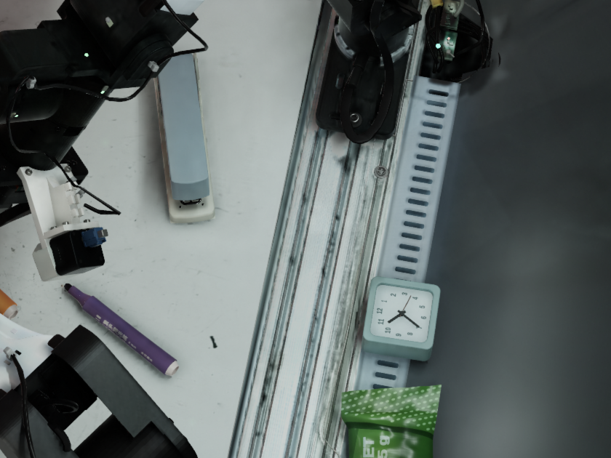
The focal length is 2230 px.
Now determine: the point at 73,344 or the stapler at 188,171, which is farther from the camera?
The stapler at 188,171.
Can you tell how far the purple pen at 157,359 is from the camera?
1.87 meters.
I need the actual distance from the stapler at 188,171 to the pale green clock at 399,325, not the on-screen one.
0.22 meters.
